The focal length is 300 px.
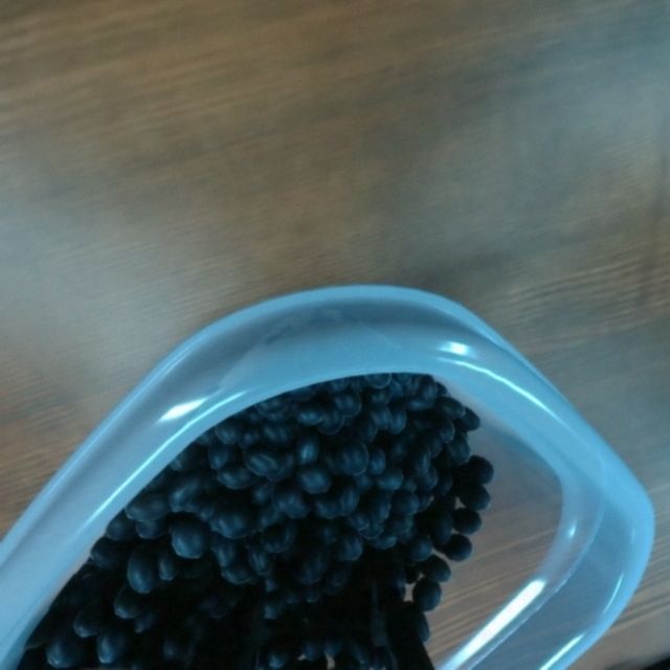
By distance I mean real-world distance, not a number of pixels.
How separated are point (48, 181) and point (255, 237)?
2.36 inches

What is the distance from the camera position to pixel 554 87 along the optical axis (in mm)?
103

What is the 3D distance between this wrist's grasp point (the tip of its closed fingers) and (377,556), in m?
0.023

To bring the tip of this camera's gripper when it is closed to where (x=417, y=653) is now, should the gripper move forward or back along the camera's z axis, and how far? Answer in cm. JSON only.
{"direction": "back", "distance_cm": 2.8}

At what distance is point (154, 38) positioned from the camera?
0.270 feet

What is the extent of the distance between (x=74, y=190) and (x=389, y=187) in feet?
0.321

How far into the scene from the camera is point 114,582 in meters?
0.086

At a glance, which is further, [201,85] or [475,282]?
[475,282]

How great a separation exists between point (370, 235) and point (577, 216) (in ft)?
0.277

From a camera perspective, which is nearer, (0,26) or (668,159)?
(0,26)

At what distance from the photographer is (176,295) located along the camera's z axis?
0.342 feet

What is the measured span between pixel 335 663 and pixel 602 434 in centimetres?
16.7

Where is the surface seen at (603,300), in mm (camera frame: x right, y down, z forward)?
(119, -15, 134)

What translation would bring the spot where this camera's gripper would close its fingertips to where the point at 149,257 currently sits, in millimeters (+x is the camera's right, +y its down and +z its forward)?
(-56, -106, 4)

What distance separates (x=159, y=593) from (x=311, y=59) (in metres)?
0.164

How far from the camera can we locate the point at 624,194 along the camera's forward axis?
0.119m

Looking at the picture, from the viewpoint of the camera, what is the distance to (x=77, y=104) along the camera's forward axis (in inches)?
3.31

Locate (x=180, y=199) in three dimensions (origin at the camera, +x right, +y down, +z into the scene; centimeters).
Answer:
(-4.9, -4.3, 9.5)

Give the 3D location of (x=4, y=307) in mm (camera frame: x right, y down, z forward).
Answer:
(-106, -9, 97)

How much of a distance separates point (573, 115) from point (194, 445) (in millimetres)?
167

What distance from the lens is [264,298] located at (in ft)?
0.360

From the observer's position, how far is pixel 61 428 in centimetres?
11.3

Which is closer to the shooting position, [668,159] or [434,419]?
[434,419]

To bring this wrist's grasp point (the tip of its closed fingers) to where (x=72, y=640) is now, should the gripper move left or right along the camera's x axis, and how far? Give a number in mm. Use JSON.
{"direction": "left", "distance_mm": 62}

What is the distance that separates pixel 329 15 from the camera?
87 millimetres
